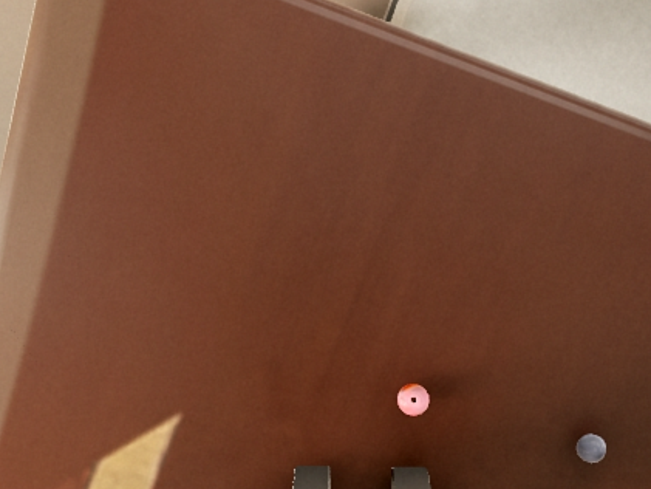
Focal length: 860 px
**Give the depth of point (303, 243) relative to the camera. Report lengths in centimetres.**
17.5 cm or so.

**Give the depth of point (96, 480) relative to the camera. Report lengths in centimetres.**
19.1 cm or so.

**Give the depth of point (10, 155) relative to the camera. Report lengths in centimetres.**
17.2 cm or so.

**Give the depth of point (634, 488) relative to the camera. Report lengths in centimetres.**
18.9 cm or so.

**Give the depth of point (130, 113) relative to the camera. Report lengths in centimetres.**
16.9 cm or so.

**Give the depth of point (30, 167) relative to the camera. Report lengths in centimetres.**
17.2 cm or so.

